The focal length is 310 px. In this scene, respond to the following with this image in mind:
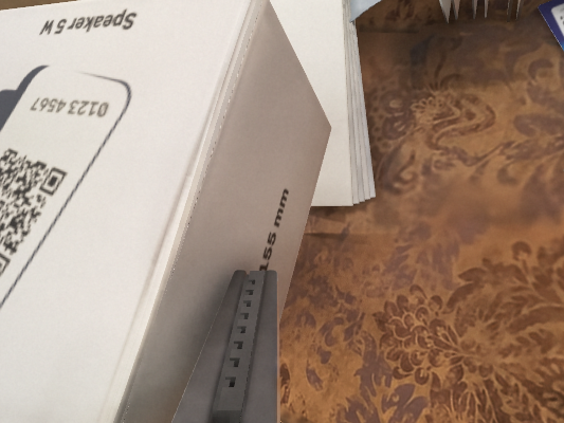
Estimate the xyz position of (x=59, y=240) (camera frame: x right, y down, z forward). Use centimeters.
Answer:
(-5.4, 0.7, 7.8)

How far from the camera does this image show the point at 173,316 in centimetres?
6.9

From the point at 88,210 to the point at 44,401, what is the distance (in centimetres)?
4.1

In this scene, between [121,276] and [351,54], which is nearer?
[121,276]

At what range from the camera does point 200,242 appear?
0.07 meters

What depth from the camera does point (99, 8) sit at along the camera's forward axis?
0.314ft

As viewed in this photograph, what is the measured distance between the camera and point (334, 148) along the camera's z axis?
0.24 metres

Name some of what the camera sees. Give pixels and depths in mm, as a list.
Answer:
- white sheets (363, 126): 239 mm

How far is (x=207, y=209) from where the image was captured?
7.3 cm

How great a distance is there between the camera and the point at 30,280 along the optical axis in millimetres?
78

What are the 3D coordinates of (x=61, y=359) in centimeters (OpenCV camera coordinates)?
(-4.7, 3.2, 6.9)

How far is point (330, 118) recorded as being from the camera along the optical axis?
23.8 cm

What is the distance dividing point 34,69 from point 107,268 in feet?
0.25

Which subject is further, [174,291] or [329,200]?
[329,200]

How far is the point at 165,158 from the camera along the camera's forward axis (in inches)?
2.79

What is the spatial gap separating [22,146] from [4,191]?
0.046 ft

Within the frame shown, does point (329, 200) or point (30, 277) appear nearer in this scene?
point (30, 277)

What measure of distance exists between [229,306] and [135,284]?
0.02m
